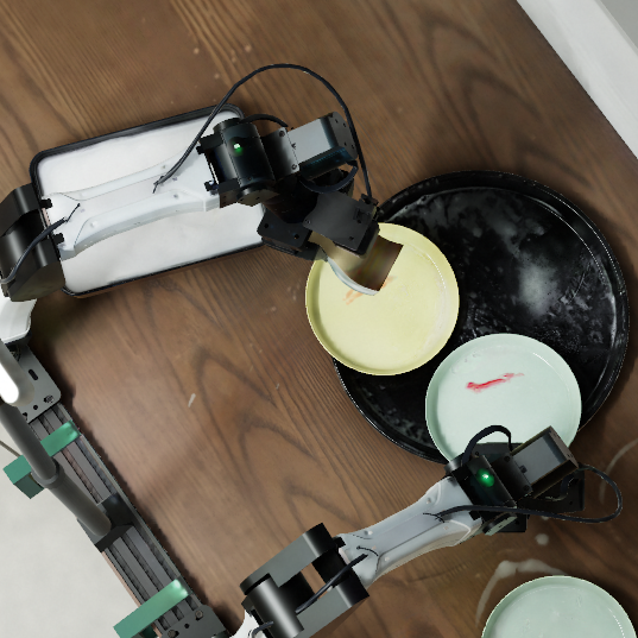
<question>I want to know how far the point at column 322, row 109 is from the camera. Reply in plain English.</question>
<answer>3.43 meters.</answer>
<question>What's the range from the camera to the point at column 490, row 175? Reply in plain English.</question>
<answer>3.38 meters, roughly.</answer>
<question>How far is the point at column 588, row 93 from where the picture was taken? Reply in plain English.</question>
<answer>Maybe 3.41 meters.</answer>
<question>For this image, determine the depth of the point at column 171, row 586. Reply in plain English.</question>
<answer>I'd estimate 3.30 meters.</answer>
